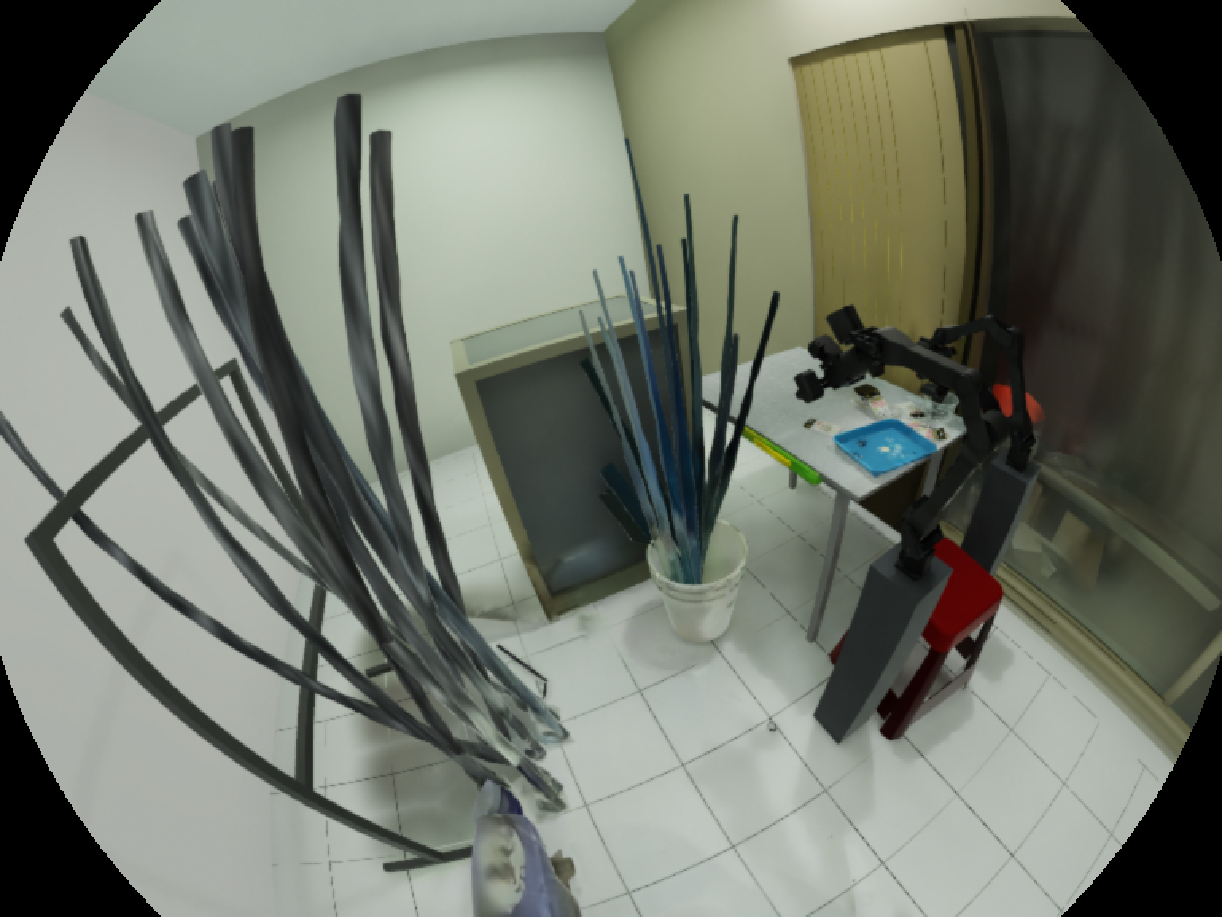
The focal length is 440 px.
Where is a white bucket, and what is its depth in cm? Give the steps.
Position in the image: (710, 612)
Edge pixels: (662, 596), (746, 569)
Apparent size = sqrt((746 - 662)^2 + (596 - 569)^2) = 88 px
Real size: about 28.7 cm
Distance from the camera = focal length * real size / apparent size = 440 * 28.7 / 88 = 143.5 cm
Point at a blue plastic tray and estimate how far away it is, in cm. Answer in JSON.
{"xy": [888, 441], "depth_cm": 113.7}
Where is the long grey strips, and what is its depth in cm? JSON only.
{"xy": [245, 282], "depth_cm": 37.4}
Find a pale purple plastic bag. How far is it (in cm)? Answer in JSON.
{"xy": [513, 890], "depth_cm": 65.2}
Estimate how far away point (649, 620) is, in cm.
167.9
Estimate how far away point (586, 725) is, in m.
1.322
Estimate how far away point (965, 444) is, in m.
0.545
